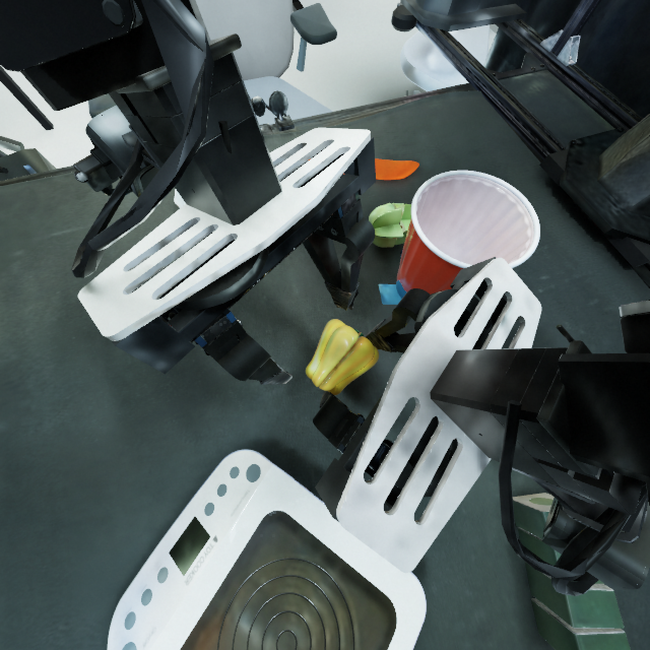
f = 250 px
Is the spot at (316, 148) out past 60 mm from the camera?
Yep.
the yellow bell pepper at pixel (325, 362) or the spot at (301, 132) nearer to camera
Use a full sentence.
Comparing the yellow bell pepper at pixel (325, 362) with the spot at (301, 132), the nearer to the camera is the yellow bell pepper at pixel (325, 362).
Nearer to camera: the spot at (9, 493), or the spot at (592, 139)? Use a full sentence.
Comparing the spot at (9, 493) and the spot at (592, 139), the smaller distance from the camera belongs to the spot at (9, 493).
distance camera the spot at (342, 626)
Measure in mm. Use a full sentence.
By my estimate, the spot at (342, 626) is 169 mm from the camera.
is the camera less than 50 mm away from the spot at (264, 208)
Nope.
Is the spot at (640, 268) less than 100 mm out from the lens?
Nope.
